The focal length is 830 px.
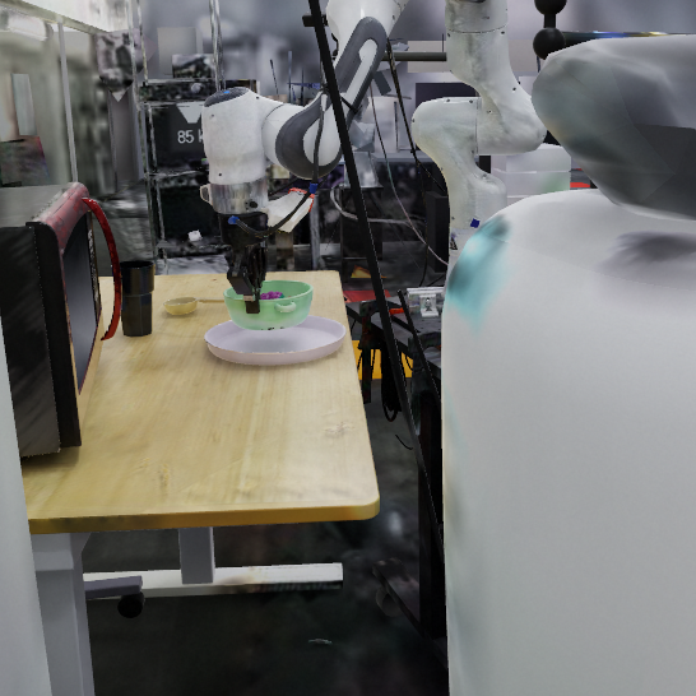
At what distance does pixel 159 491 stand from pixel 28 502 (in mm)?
139

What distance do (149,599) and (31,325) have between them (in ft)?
4.666

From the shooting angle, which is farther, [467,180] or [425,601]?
[425,601]

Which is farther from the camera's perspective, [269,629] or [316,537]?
[316,537]

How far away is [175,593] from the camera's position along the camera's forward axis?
217.8 centimetres

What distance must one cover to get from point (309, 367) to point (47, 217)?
0.514m

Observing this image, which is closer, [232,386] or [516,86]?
[232,386]

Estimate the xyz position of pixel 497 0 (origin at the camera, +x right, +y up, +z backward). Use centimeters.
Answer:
(25.6, 59.4, -136.6)

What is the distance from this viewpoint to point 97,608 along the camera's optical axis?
7.077ft

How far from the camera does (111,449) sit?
1053mm

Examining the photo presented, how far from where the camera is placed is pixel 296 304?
1.380 meters

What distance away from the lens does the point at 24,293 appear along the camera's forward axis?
926 mm

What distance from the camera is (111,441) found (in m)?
1.075

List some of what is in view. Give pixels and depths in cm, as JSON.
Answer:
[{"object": "light green pot", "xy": [270, 309], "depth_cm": 136.4}]

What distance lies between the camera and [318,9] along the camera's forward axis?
0.583 m

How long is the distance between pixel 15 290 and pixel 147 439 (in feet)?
0.865

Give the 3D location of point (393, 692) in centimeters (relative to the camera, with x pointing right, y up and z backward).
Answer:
(9.9, -73.3, -183.6)

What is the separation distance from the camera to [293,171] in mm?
1201
